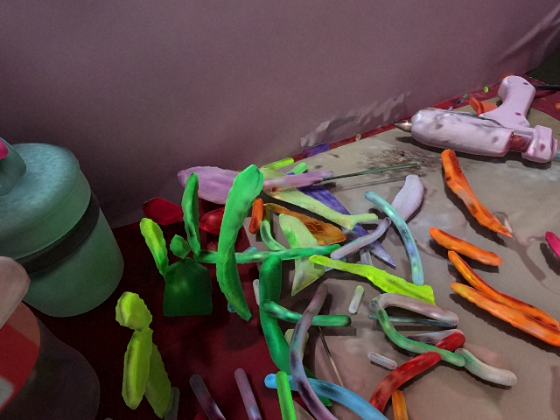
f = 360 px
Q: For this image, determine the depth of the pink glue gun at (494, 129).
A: It's 283 millimeters away.
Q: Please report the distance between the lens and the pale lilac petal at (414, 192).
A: Roughly 261 millimeters.
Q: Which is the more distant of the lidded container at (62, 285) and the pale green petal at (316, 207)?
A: Probably the pale green petal.
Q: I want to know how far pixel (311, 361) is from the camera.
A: 194 millimeters or so.
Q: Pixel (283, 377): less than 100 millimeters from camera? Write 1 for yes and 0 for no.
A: 0
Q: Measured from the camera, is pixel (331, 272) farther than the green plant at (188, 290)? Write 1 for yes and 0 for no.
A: 1
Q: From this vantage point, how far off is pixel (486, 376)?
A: Approximately 173 millimeters.
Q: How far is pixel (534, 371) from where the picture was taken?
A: I'd say 185 millimeters.
